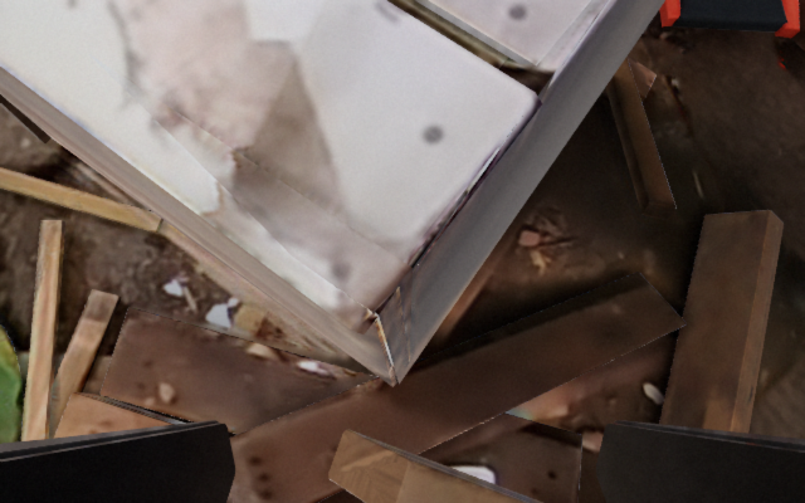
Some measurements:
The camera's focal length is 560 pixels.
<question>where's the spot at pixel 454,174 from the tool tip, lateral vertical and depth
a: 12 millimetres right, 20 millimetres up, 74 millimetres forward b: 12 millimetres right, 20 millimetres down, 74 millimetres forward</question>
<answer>a</answer>
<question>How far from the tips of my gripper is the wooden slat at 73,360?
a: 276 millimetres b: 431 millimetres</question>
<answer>b</answer>
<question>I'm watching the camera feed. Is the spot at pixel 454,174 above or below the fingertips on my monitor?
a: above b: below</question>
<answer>a</answer>
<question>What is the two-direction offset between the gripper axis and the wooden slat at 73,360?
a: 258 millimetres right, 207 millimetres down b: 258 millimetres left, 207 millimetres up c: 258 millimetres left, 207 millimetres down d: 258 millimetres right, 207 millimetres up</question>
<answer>c</answer>
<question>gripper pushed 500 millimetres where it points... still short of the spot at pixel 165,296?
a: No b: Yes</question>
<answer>a</answer>
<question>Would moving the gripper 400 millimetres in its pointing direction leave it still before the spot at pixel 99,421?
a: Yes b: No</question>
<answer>b</answer>
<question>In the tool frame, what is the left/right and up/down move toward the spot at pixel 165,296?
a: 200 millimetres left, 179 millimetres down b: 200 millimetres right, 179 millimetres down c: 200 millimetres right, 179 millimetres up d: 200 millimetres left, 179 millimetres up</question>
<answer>a</answer>
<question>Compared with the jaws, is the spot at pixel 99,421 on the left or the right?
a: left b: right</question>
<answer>a</answer>
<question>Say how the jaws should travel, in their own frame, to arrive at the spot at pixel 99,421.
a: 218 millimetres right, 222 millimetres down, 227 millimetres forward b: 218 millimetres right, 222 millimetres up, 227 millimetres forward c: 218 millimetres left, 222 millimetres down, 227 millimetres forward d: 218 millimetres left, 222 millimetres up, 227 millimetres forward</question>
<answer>c</answer>
